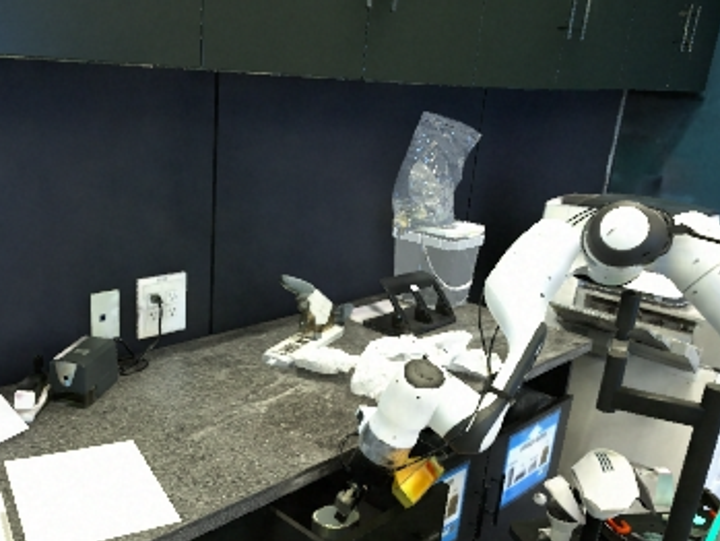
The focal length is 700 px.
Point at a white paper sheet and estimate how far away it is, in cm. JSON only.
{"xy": [120, 498], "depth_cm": 111.4}
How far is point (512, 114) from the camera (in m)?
2.549
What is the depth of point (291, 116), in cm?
182.3
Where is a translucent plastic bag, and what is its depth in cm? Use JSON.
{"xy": [448, 145], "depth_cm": 210.6}
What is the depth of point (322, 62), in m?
1.405
